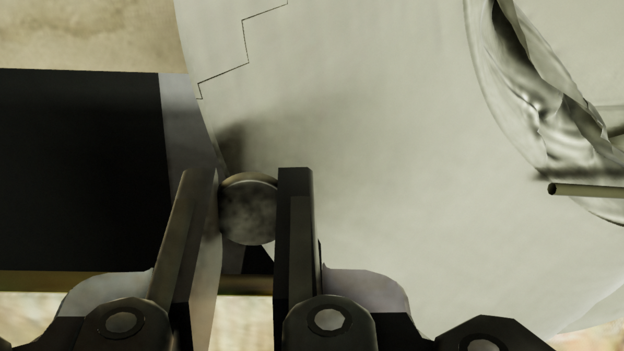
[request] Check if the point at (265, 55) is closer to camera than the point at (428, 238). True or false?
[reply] true
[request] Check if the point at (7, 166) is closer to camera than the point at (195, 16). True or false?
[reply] false
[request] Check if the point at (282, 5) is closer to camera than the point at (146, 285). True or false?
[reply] false
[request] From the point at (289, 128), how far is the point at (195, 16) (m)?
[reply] A string stretched from the point at (289, 128) to the point at (195, 16) would measure 0.040 metres.
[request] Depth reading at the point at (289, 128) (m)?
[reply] The z-distance from the camera to the point at (289, 128) is 0.157 metres.
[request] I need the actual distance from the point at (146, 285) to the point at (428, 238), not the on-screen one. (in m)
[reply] The estimated distance from the point at (428, 238) to the point at (146, 285) is 0.134 metres.
